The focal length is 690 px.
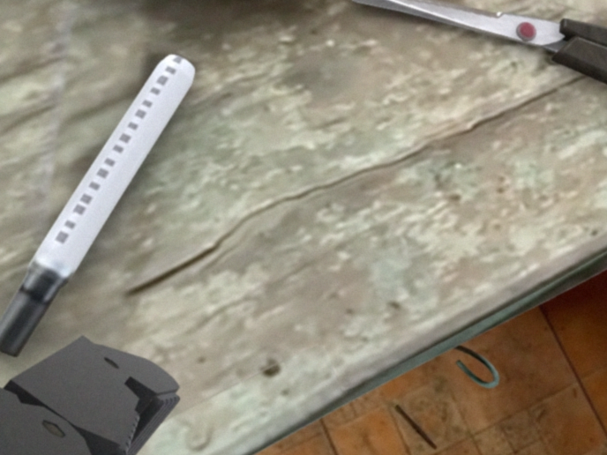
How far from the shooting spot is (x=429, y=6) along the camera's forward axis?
31.8 centimetres

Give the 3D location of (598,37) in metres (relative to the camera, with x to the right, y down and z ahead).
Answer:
(0.139, -0.089, 0.317)

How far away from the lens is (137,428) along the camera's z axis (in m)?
0.158

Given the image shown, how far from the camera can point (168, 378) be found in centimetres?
17.9

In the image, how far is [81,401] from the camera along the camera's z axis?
0.383ft

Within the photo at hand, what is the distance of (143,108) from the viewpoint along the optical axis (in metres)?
0.280

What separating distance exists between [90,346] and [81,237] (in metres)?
0.123

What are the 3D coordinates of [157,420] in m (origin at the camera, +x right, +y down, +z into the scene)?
(-0.035, 0.047, 0.167)

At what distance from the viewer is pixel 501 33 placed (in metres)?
0.318

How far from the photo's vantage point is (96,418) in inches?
4.51

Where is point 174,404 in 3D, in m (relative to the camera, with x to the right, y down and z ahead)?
(-0.032, 0.044, 0.171)

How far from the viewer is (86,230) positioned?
267 millimetres

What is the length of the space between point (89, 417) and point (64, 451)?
0.018m

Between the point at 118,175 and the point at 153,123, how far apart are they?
0.026 meters

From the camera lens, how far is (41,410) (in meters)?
0.102
